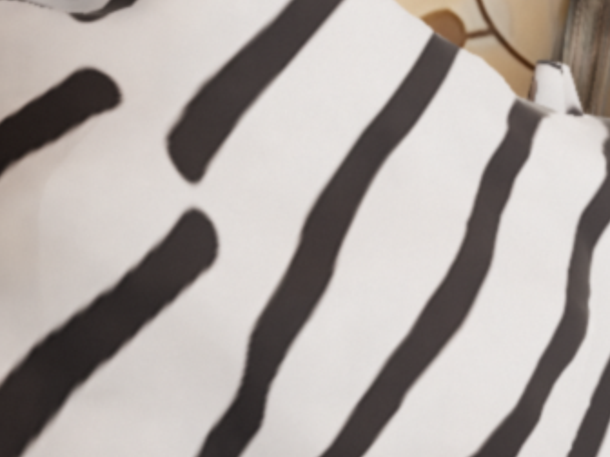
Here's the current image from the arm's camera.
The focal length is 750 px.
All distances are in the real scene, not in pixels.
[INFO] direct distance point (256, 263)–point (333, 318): 1cm
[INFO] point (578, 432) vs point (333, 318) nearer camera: point (333, 318)
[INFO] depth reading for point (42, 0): 11cm
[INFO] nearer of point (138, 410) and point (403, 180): point (138, 410)
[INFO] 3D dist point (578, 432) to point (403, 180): 5cm
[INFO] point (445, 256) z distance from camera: 9cm
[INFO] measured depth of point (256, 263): 8cm
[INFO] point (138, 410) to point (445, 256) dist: 4cm
